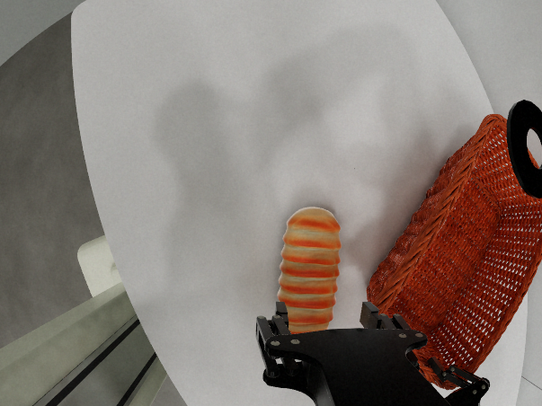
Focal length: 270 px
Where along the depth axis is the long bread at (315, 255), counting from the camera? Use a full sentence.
The z-distance from the camera to the long bread at (315, 255) is 26.2 cm.

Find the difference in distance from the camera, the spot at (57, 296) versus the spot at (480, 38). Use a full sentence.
How much farther the spot at (57, 296) is than the spot at (480, 38) from the camera: 72.9 cm.

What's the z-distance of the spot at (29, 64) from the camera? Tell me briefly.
The spot at (29, 64) sits 99.6 cm from the camera.

